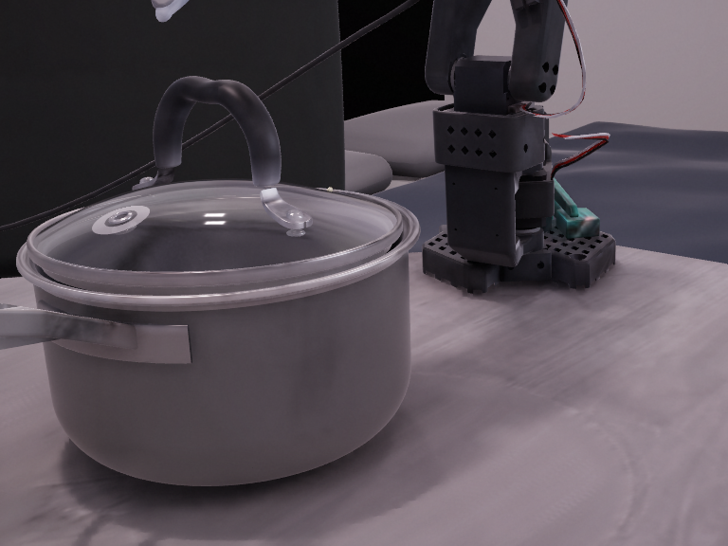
> Say whether the saucepan near (143, 417) is located less than 700 millimeters from the camera that shot this. Format: JSON
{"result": true}
> Range to the spot at (449, 318) in millimetres? Format: JSON
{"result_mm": 582}
> Can you tell me which is farther away, the spot at (440, 353) or the spot at (680, 281)? Format: JSON
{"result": "spot at (680, 281)"}
> Checking: how far is the spot at (197, 109) from my camera right now in millimetres? Format: JSON
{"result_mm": 1196}
> Distance of the spot at (118, 502) from the lens in millimetres? Format: JSON
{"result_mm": 413}
> I want to know how far the spot at (516, 172) is from the camera. Give it in millimetres. Format: JSON
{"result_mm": 584}
